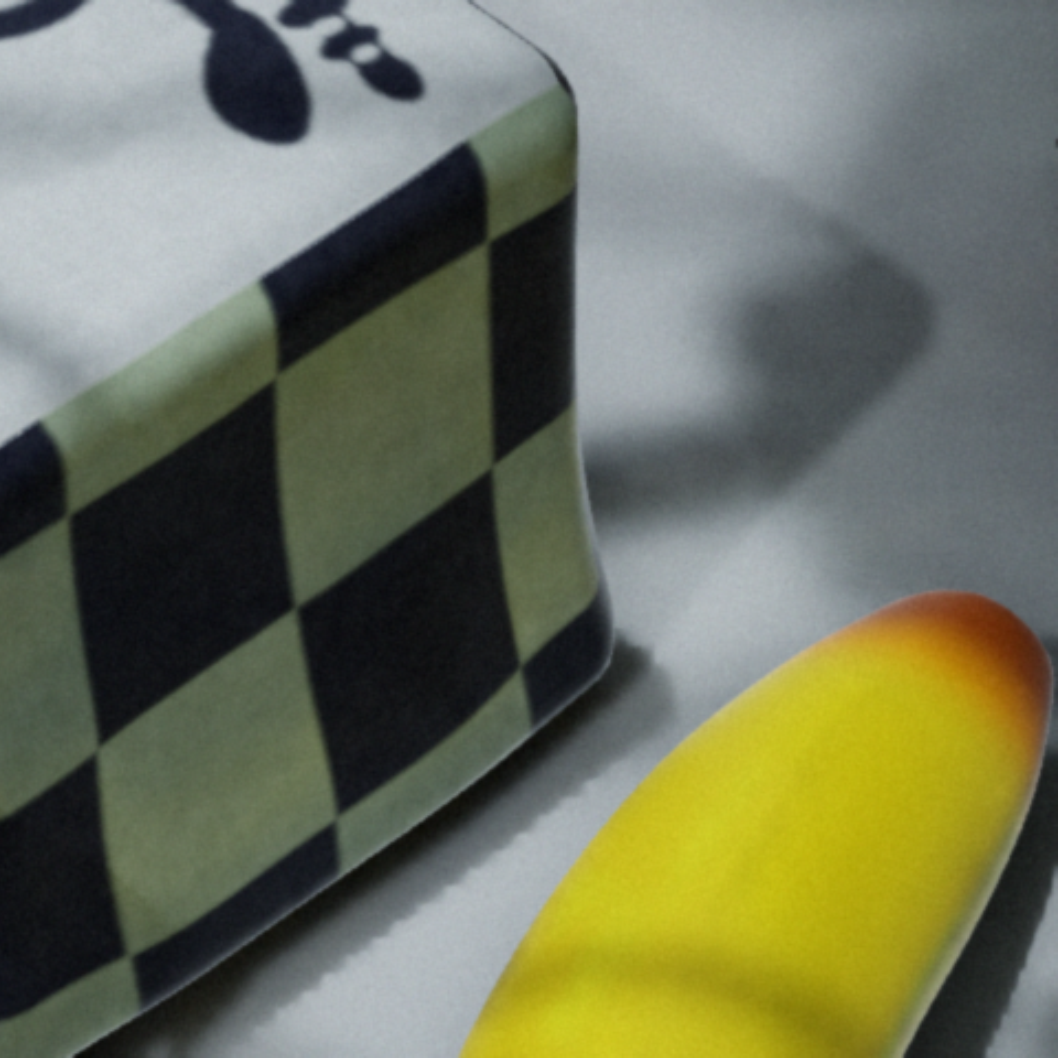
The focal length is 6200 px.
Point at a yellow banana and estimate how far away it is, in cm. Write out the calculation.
Pixel: (717, 880)
Edges: (643, 778), (954, 964)
Apparent size = sqrt((954 - 643)^2 + (964 - 778)^2) = 362 px
True size: about 3.2 cm
Depth = focal length * true size / apparent size = 6200 * 3.2 / 362 = 54.8 cm
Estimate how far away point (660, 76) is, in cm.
65.1
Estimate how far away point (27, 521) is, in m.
0.513
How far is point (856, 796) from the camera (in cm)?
54.0
